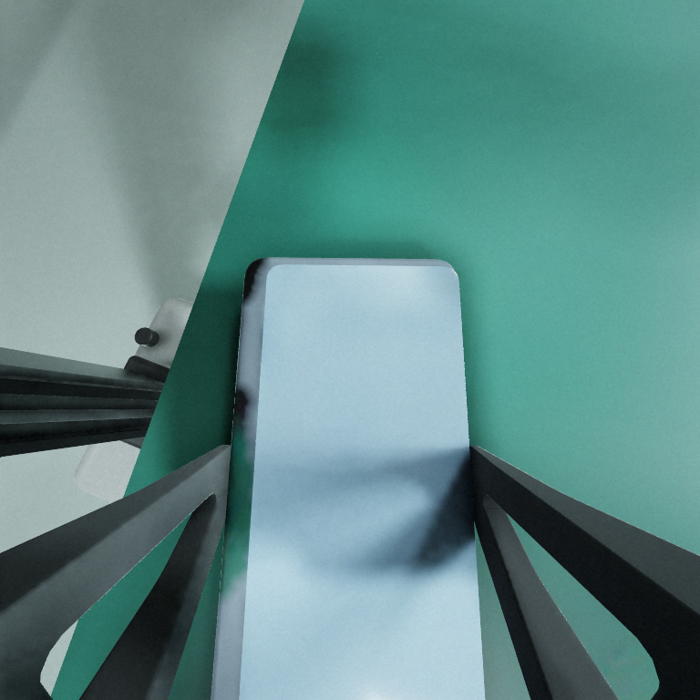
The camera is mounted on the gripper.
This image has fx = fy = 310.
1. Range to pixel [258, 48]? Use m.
Close to 1.106 metres.
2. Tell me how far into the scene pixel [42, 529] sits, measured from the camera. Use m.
Close to 0.809 metres.
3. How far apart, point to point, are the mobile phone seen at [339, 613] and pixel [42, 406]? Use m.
The distance is about 0.448 metres.
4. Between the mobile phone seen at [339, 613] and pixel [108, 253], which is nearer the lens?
The mobile phone seen at [339, 613] is closer to the camera.
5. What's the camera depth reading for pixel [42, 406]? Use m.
Around 0.360 metres.
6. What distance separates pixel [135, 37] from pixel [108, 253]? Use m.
0.848 metres or so.
